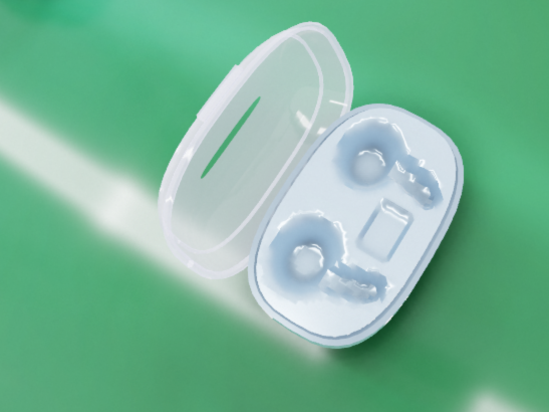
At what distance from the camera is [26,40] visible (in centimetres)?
21.3

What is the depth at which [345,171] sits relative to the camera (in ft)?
0.51

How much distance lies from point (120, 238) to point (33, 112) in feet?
0.20

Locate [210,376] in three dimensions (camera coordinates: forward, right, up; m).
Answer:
(0.166, -0.019, -0.048)

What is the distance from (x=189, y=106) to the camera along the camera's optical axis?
0.630ft

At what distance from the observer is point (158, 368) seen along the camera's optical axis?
0.17 meters

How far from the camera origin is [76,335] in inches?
6.95

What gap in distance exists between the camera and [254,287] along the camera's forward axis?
0.470 feet

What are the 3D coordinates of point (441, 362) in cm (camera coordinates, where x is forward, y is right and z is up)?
(15.7, 4.5, -4.3)

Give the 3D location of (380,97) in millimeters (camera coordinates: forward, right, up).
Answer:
(182, 32, 33)

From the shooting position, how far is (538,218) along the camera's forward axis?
163 mm

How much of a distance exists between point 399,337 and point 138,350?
2.99 inches

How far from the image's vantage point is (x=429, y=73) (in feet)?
0.60

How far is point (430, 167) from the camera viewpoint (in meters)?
0.15

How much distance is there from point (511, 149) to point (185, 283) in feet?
0.34
